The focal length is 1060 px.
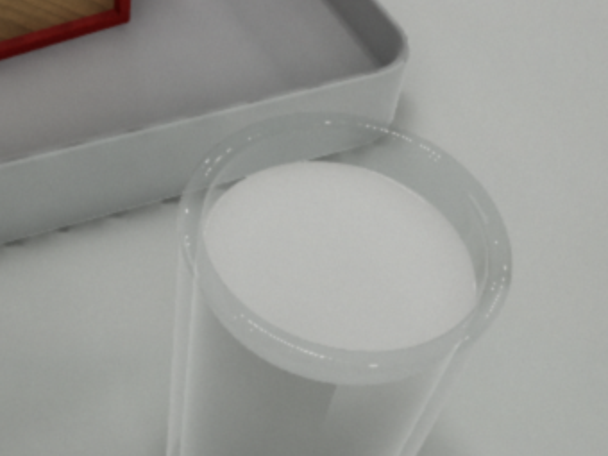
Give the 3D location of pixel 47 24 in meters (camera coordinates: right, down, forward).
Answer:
(-0.079, -0.063, 0.324)

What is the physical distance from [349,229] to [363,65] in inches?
6.11

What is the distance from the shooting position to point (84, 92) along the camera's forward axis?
315 mm

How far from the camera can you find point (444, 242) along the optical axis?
0.191m

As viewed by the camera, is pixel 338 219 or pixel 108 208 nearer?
pixel 338 219

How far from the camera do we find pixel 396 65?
0.307m

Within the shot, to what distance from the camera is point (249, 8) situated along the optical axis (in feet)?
1.163

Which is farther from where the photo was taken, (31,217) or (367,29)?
(367,29)

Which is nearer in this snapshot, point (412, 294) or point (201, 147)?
point (412, 294)

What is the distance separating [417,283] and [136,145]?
0.115 metres

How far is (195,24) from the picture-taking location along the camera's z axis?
13.57 inches

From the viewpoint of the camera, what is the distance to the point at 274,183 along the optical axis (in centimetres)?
19.4

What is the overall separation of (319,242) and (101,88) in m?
0.152

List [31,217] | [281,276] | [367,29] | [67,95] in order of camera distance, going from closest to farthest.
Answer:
[281,276]
[31,217]
[67,95]
[367,29]

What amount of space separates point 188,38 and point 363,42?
2.23 inches

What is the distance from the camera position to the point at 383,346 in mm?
174

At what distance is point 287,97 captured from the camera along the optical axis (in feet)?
0.954

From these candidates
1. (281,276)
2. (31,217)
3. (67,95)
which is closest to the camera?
(281,276)

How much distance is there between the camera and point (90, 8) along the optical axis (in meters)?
0.330

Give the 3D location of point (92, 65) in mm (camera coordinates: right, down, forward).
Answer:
(-65, -50, 324)

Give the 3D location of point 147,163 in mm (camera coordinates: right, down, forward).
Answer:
(-42, -17, 282)
